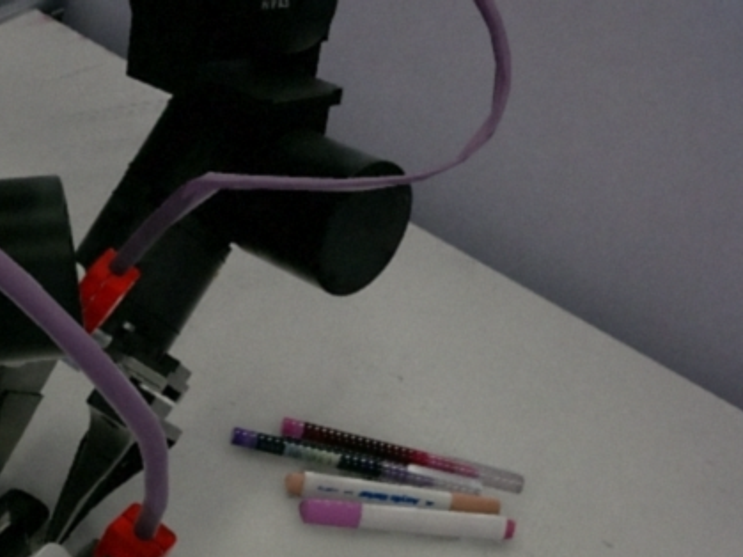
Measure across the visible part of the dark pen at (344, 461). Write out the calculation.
Real span ≈ 10.2 cm
Edge pixels: (230, 435), (410, 477)
Span in the image = √((410 − 230)² + (477 − 435)²) = 185 px
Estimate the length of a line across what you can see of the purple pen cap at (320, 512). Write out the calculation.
Real span ≈ 3.3 cm
Edge pixels: (298, 510), (361, 516)
Span in the image = √((361 − 298)² + (516 − 510)²) = 63 px
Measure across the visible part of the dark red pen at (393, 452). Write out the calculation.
Real span ≈ 10.3 cm
Edge pixels: (280, 424), (455, 468)
Span in the image = √((455 − 280)² + (468 − 424)²) = 180 px
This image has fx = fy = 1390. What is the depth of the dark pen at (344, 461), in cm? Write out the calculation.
Distance = focal length × real span / span in the image = 1390 × 10.2 / 185 = 76.6 cm
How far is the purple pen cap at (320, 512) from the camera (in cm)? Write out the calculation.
Distance = focal length × real span / span in the image = 1390 × 3.3 / 63 = 72.8 cm
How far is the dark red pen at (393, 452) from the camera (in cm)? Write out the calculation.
Distance = focal length × real span / span in the image = 1390 × 10.3 / 180 = 79.5 cm
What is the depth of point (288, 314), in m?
0.851
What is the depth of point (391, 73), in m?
0.997
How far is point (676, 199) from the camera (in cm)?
93.9
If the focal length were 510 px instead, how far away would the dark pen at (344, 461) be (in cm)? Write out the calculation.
Distance = focal length × real span / span in the image = 510 × 10.2 / 185 = 28.1 cm
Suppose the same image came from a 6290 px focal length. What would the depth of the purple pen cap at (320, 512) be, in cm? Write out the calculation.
Distance = focal length × real span / span in the image = 6290 × 3.3 / 63 = 329.5 cm
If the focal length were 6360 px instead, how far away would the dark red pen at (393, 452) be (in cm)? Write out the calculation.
Distance = focal length × real span / span in the image = 6360 × 10.3 / 180 = 363.9 cm
